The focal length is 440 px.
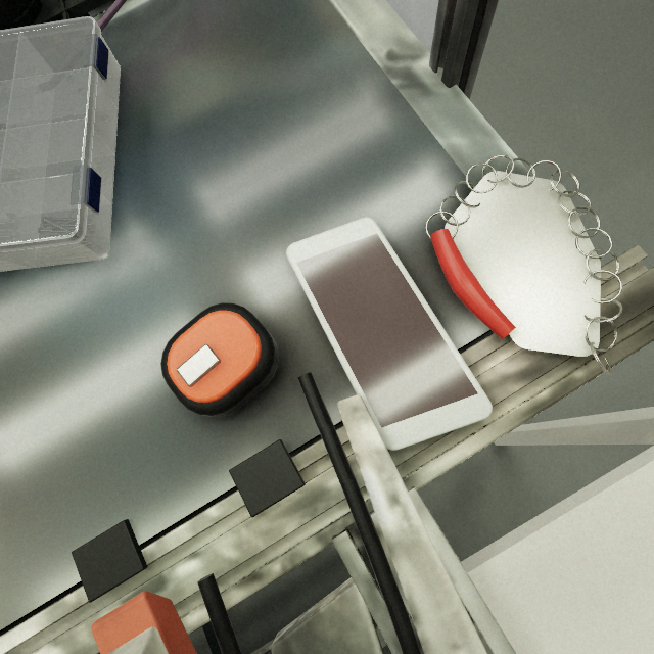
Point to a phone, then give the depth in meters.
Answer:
(379, 323), 0.302 meters

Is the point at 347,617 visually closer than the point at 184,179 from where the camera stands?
Yes

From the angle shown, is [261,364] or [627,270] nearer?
[261,364]

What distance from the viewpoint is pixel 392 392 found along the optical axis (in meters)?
0.289

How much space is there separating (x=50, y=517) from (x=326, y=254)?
0.263 m

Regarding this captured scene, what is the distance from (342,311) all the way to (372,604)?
181 mm

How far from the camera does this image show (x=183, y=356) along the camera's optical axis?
0.935ft

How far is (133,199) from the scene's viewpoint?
0.358 metres

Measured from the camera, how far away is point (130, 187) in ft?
1.186

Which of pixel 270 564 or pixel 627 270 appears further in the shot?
pixel 627 270

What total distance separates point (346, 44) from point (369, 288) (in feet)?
0.754

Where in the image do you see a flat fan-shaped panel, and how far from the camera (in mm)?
[516,267], 306 mm

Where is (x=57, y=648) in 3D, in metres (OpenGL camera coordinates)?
(-0.170, -0.203, -0.275)

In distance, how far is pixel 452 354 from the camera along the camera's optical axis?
29.2 cm

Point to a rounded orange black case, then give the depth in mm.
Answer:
(233, 345), 284 mm

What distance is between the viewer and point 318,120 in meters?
0.362

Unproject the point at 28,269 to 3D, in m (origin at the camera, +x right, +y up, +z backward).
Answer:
(-0.240, 0.046, -0.350)

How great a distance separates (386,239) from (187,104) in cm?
21.8

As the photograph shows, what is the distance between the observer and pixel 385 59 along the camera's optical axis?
14.60 inches

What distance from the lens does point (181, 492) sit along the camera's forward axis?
0.962 ft
